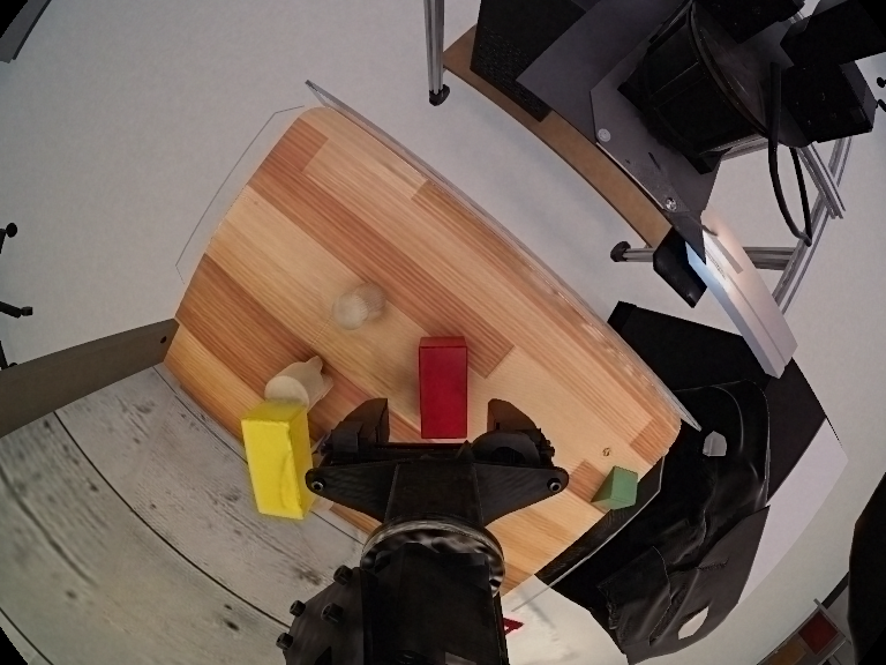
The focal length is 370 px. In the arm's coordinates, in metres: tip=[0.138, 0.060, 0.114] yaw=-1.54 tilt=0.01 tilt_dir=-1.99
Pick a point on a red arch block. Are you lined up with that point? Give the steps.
Red arch block: at (445, 390)
Where the gripper would land: (438, 396)
Offset right in the image ≈ 0.005 m
Offset up in the image ≈ 0.004 m
Image right, in the arm's axes = (cos(yaw), sin(yaw)) = (cos(-1.54), sin(-1.54)) = (0.031, -1.000)
Image up, in the arm's axes = (-sin(yaw), cos(yaw)) = (1.000, 0.031)
Move = offset right · image right + offset up · image up = 0.005 · (0.031, -1.000) + 0.004 · (1.000, 0.031) = (0.004, -0.005) m
Goal = tip + move = (0.138, 0.060) + (0.004, -0.005) = (0.142, 0.055) m
Distance to move = √(0.004² + (-0.005)²) = 0.006 m
Lined up (within 0.02 m)? 0.006 < 0.02, so yes
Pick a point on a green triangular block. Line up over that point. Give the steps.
Green triangular block: at (621, 491)
Where the gripper would land: (438, 396)
Offset right in the image ≈ 0.147 m
Offset up in the image ≈ -0.094 m
Image right, in the arm's axes = (cos(yaw), sin(yaw)) = (cos(-1.54), sin(-1.54)) = (0.031, -1.000)
Image up, in the arm's axes = (-sin(yaw), cos(yaw)) = (1.000, 0.031)
Move = offset right · image right + offset up · image up = 0.147 · (0.031, -1.000) + (-0.094) · (1.000, 0.031) = (-0.089, -0.150) m
Goal = tip + move = (0.138, 0.060) + (-0.089, -0.150) = (0.049, -0.090) m
Distance to move = √((-0.089)² + (-0.150)²) = 0.174 m
Lined up before the move (within 0.02 m)? 0.174 ≥ 0.02, so no
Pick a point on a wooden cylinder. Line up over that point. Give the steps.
Wooden cylinder: at (303, 381)
Where the gripper would land: (438, 396)
Offset right in the image ≈ -0.076 m
Offset up in the image ≈ 0.015 m
Image right, in the arm's axes = (cos(yaw), sin(yaw)) = (cos(-1.54), sin(-1.54)) = (0.031, -1.000)
Image up, in the arm's axes = (-sin(yaw), cos(yaw)) = (1.000, 0.031)
Move = offset right · image right + offset up · image up = -0.076 · (0.031, -1.000) + 0.015 · (1.000, 0.031) = (0.013, 0.076) m
Goal = tip + move = (0.138, 0.060) + (0.013, 0.076) = (0.151, 0.136) m
Distance to move = √(0.013² + 0.076²) = 0.077 m
Lined up before the move (within 0.02 m)? 0.077 ≥ 0.02, so no
